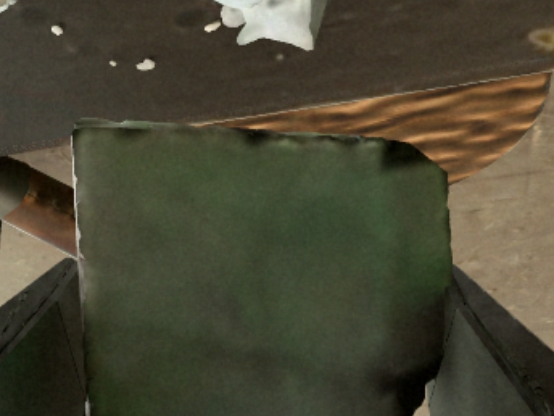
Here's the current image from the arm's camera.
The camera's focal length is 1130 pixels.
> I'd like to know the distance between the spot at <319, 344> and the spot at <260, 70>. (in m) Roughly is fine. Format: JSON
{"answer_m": 0.16}
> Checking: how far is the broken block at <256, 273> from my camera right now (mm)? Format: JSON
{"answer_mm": 130}
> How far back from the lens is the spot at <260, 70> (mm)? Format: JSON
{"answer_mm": 283}
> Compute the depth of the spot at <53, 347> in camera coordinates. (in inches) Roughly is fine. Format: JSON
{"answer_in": 5}
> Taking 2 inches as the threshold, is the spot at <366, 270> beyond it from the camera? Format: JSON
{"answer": true}
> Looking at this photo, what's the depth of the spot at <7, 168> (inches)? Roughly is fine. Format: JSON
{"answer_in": 12}
